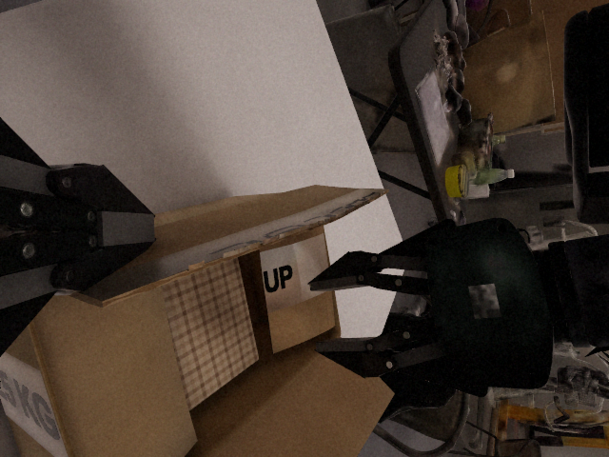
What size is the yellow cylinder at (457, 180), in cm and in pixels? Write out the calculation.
True span: about 10.7 cm
Endpoints: (457, 165), (457, 197)
Span in the image = 197 - 165 = 32 px
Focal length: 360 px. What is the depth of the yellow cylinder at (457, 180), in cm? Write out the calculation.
Depth = focal length * true span / span in the image = 360 * 10.7 / 32 = 120.4 cm
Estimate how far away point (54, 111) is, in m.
0.240
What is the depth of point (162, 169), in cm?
30.3
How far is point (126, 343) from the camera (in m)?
0.181
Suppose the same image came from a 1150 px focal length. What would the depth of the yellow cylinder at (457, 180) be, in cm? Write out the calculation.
Depth = focal length * true span / span in the image = 1150 * 10.7 / 32 = 384.5 cm
